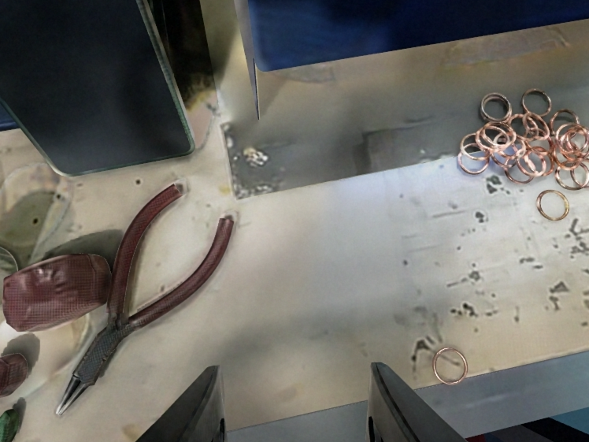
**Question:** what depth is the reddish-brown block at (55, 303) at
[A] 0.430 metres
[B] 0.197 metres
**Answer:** B

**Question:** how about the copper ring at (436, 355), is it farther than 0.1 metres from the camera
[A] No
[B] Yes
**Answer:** B

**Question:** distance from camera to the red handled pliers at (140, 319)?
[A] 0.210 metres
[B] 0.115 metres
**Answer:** A

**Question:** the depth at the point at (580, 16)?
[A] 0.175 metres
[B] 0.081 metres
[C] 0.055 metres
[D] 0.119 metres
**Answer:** D

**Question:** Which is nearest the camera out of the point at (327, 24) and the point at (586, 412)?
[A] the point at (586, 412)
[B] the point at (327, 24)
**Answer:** B

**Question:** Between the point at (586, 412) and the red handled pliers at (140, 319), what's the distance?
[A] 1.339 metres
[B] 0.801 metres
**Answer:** B

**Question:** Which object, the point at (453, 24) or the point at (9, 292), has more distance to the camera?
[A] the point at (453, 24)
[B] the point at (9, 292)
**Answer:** B

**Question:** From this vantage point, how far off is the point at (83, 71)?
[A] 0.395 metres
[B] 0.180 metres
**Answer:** B

